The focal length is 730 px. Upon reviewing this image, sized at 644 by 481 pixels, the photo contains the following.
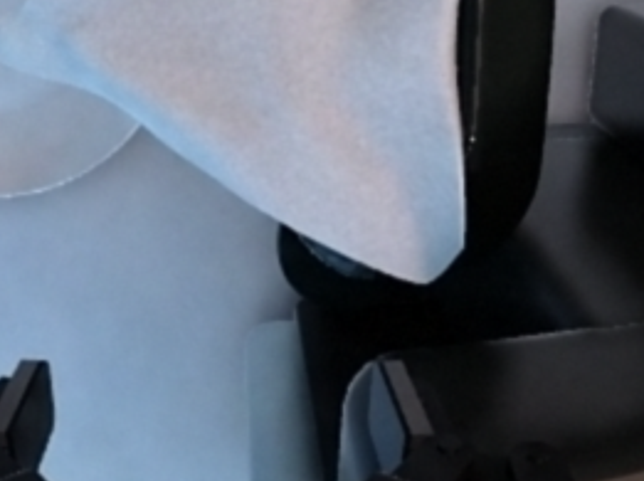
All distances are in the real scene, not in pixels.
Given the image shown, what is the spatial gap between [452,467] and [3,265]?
43.7 cm

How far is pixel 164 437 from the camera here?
0.596 m

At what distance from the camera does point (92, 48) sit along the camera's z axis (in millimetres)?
216

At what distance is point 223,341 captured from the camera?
1.813ft

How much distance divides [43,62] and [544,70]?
0.196 m

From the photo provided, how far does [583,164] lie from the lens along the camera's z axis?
43.8cm

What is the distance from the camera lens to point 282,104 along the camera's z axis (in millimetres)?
232

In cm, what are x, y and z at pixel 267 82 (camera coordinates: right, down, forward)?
(-1.7, -5.0, 22.8)

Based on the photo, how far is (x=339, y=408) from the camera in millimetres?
430

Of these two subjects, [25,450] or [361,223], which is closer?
[25,450]

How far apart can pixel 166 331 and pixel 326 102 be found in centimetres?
34.9

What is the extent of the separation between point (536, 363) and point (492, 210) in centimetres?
7.1

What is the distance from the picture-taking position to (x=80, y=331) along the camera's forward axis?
533 mm

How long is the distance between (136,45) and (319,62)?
5.8 cm

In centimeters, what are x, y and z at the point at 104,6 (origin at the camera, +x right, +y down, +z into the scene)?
(-6.6, -7.1, 20.8)

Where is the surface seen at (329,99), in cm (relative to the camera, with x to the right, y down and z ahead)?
(0.3, -4.5, 23.4)

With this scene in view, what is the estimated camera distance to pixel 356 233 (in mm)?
263

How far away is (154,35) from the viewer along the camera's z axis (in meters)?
0.217

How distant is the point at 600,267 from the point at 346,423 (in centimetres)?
14.5
